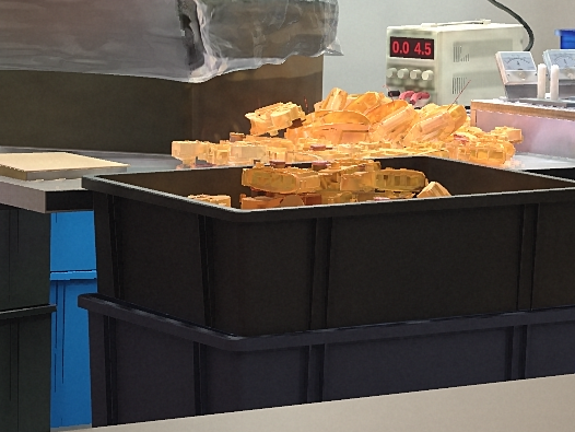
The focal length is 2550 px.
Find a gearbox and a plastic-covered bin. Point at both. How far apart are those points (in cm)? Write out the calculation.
Gearbox: pixel (282, 182), depth ~ 330.1 cm
Plastic-covered bin: pixel (75, 34), depth ~ 368.7 cm
Offset across the image ~ 37.7 cm
Depth offset = 368.7 - 330.1 = 38.6 cm
Total distance = sqrt(offset across the image**2 + depth offset**2) = sqrt(37.7**2 + 38.6**2) = 54.0 cm
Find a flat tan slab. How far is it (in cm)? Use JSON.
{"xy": [61, 160], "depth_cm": 345.9}
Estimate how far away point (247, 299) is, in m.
2.927
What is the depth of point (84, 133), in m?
3.730
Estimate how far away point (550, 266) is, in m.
3.168
